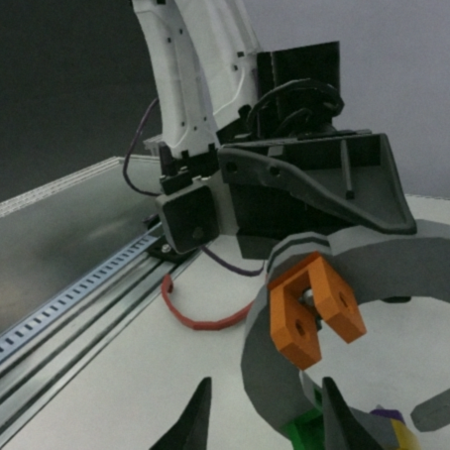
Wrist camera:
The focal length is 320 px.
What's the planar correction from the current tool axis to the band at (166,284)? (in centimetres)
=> 13.2 left; 3.1 down
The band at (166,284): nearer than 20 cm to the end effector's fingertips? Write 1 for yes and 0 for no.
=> 0
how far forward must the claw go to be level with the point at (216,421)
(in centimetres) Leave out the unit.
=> 13.3
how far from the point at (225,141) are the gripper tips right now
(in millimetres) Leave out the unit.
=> 268
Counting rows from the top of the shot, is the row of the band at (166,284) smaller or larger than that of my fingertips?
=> smaller
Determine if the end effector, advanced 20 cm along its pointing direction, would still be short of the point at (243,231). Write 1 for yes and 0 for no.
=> 0
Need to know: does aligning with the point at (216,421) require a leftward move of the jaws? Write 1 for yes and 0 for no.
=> 1
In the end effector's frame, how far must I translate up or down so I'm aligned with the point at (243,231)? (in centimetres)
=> 6.4 up
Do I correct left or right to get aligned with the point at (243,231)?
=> left
